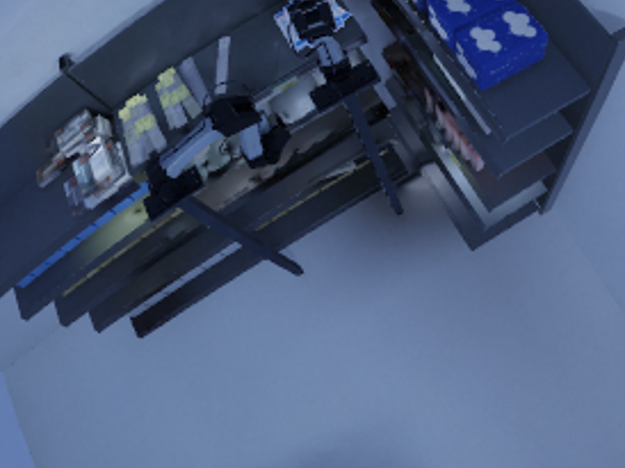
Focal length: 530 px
(1) the depth at point (138, 101)?
Solution: Approximately 1.76 meters.
(2) Estimate the true distance between point (486, 12) and point (295, 7).
Solution: Approximately 0.58 meters.
(3) What's the depth to point (461, 23)?
Solution: Approximately 1.32 meters.
(4) Find the distance between point (486, 12) and the camera.
Solution: Approximately 1.31 meters.
(5) Could you estimate how far point (372, 76) is from the camera?
Solution: Approximately 1.50 meters.
(6) Could you estimate how far point (231, 126) is from the camera?
Solution: Approximately 1.43 meters.
(7) Measure how far point (240, 99) and point (461, 23) are from each other.
Solution: Approximately 0.65 meters.
(8) Estimate the camera's range to point (295, 7).
Solution: Approximately 1.08 meters.
